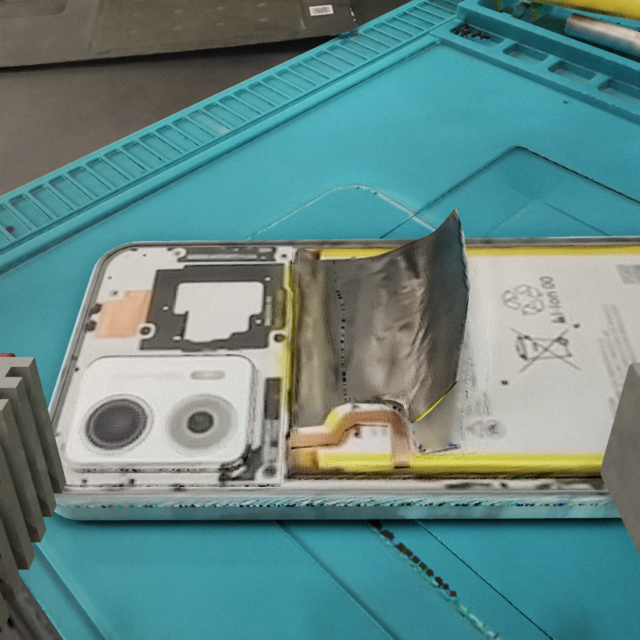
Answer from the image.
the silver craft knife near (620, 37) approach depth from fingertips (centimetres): 20.1
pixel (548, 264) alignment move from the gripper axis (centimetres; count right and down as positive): (5.4, 2.2)
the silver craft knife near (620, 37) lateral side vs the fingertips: right
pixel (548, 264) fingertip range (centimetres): 10.4
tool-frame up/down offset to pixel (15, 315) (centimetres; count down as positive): 3.5
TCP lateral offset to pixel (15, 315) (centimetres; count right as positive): -7.9
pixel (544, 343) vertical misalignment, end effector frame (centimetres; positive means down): 2.9
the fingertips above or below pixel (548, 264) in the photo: below
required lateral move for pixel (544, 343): right
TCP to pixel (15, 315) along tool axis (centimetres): 8.4
